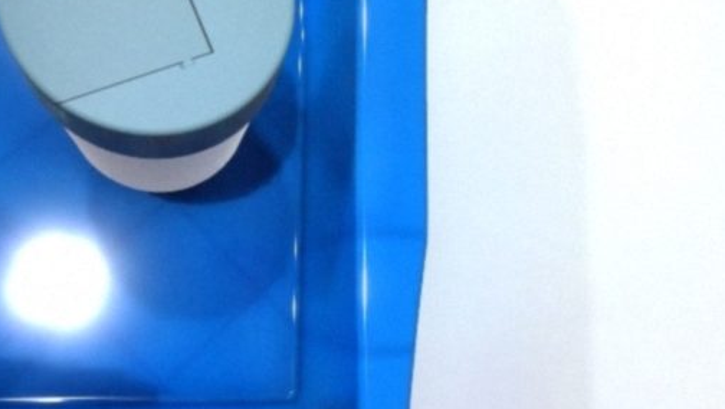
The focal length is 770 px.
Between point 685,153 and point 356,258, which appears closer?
point 356,258

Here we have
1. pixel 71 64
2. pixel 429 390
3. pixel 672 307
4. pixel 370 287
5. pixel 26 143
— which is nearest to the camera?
pixel 71 64

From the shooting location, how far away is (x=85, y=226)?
204 mm

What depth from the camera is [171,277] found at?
207 millimetres

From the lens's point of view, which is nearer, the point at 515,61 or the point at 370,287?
the point at 370,287

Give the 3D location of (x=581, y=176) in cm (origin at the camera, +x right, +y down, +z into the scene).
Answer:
(7.0, -0.9, 24.4)

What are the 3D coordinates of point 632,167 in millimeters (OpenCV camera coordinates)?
(87, -12, 249)

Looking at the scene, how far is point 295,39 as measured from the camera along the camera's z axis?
223mm

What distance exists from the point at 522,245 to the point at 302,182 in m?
0.07

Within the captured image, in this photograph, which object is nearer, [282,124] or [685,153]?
[282,124]

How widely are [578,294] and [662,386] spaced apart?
0.133ft

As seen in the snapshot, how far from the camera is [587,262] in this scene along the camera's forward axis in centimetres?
24.1

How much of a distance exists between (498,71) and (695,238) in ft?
0.28

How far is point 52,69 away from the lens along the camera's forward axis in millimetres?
128

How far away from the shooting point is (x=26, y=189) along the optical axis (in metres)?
0.20

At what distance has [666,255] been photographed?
248mm

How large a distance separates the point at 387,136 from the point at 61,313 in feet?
0.34

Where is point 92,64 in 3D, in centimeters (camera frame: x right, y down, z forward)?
(-4.5, -2.3, 12.9)

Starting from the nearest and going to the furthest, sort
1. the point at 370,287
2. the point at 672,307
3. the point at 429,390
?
the point at 370,287 < the point at 429,390 < the point at 672,307

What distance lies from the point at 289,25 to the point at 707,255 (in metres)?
0.18

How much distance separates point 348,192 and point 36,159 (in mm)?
94

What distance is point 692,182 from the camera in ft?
0.83

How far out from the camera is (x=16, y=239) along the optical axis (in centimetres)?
19.9
